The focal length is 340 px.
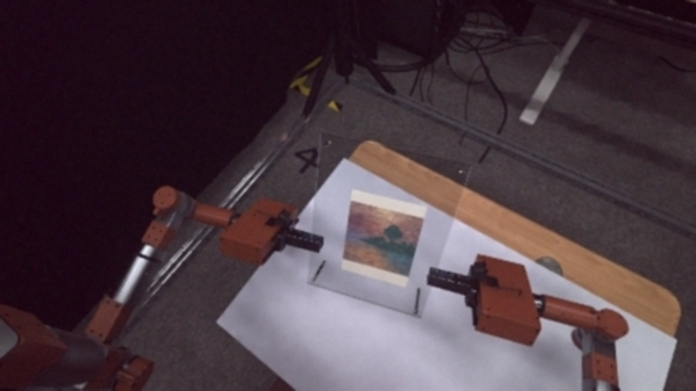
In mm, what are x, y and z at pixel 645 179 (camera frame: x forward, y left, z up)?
(1546, -1366, 72)

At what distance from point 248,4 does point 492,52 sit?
1417 mm

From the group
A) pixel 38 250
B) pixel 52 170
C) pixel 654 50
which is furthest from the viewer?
pixel 654 50

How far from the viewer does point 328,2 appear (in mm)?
1527

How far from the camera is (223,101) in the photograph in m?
1.352

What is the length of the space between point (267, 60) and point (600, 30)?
61.22 inches

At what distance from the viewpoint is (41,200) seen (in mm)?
962

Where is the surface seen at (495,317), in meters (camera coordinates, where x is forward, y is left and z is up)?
(0.522, -0.229, -0.189)

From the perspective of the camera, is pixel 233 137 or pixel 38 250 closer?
pixel 38 250

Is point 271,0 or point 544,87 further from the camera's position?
point 544,87

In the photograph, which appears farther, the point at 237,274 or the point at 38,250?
the point at 237,274

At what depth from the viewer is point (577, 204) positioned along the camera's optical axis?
4.988ft

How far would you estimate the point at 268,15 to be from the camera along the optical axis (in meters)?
1.328

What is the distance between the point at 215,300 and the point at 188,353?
222 mm

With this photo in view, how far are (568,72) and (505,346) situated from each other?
1780mm

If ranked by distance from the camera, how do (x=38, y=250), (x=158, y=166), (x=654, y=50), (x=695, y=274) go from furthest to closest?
(x=654, y=50), (x=695, y=274), (x=158, y=166), (x=38, y=250)

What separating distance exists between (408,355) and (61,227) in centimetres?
110.4

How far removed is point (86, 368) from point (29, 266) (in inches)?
33.04

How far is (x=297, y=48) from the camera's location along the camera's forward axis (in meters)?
1.575

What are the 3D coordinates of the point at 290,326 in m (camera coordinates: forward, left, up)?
(0.730, 0.125, -0.285)

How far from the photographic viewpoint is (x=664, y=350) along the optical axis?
65.5 centimetres

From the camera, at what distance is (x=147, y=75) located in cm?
104.4

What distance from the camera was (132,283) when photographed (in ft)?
2.017
